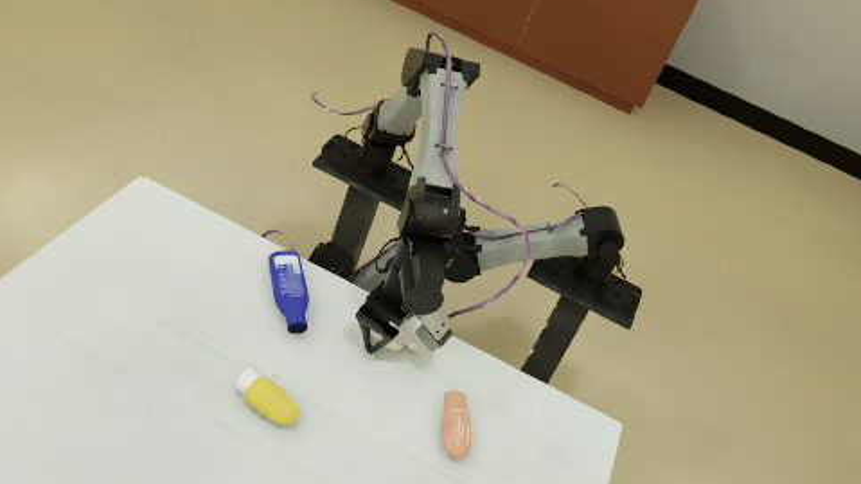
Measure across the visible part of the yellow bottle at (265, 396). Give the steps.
Actual size ≈ 9.7 cm
Opposite edges: (240, 375), (295, 420)
Size in the image = √((295 - 240)² + (420 - 375)²) = 71 px
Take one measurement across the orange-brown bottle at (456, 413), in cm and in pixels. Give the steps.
Actual size ≈ 10.0 cm
Opposite edges: (456, 390), (456, 456)
Size in the image = 456 - 390 = 66 px
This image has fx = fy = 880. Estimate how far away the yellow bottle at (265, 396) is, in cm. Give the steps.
Depth = focal length · actual size / size in the image = 880 · 9.7 / 71 = 120.2 cm
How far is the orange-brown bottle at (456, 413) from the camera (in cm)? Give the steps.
Depth = focal length · actual size / size in the image = 880 · 10.0 / 66 = 133.3 cm
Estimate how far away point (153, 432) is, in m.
1.127
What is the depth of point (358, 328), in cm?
138.8
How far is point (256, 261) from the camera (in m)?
1.434
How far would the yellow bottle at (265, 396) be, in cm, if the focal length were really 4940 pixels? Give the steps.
Depth = focal length · actual size / size in the image = 4940 · 9.7 / 71 = 674.9 cm
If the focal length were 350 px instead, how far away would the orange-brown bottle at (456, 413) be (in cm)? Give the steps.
Depth = focal length · actual size / size in the image = 350 · 10.0 / 66 = 53.0 cm
